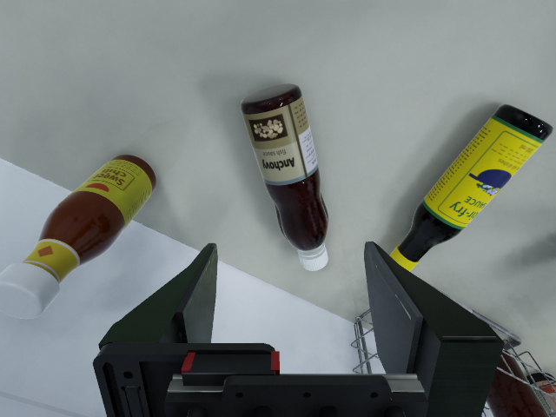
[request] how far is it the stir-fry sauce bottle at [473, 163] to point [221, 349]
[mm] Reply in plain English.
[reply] Straight line: 265 millimetres.
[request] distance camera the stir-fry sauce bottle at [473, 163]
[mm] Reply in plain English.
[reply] Estimated at 269 millimetres.
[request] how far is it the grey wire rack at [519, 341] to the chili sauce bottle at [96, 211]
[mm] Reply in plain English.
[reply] Best guess: 547 millimetres.
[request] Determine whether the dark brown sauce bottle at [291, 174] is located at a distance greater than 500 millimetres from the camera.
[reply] Nope.
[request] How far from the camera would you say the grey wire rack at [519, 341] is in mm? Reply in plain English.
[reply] 435 millimetres, roughly.
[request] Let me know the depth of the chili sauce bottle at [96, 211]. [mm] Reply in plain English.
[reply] It's 237 millimetres away.
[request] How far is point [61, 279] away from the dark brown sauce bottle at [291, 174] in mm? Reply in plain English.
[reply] About 183 millimetres.
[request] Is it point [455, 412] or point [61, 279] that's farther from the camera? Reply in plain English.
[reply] point [61, 279]
